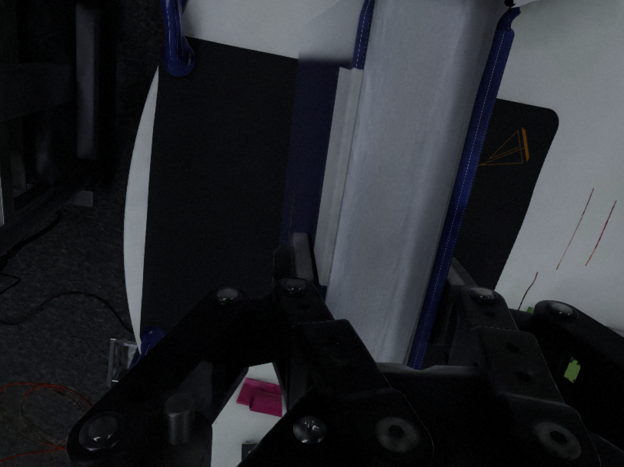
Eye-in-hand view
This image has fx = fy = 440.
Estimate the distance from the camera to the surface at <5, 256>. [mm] Relative to the camera, the surface at <5, 256> sits at a depth of 954 mm.
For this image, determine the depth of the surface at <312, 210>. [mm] Measured from the camera, the surface at <312, 210> is 163 mm away.
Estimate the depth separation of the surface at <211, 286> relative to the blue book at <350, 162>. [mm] Seen from the camera, the surface at <211, 286> lies further off than the blue book at <350, 162> by about 411 mm.
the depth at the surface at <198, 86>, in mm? The surface at <198, 86> lies at roughly 442 mm from the camera.
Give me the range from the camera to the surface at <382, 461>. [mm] Looking through the camera, the surface at <382, 461> is about 64 mm away.
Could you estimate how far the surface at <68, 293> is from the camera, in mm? From the viewpoint of this photo, the surface at <68, 293> is 1294 mm away.
